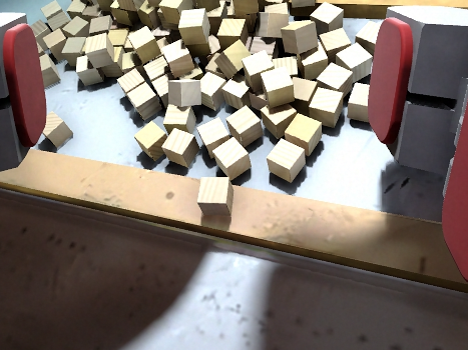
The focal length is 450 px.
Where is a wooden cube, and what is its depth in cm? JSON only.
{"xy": [279, 82], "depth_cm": 16.8}
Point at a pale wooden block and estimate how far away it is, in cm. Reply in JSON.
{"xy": [220, 187], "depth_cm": 15.3}
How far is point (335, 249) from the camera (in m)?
0.144
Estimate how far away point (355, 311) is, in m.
0.141
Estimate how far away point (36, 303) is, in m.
0.169
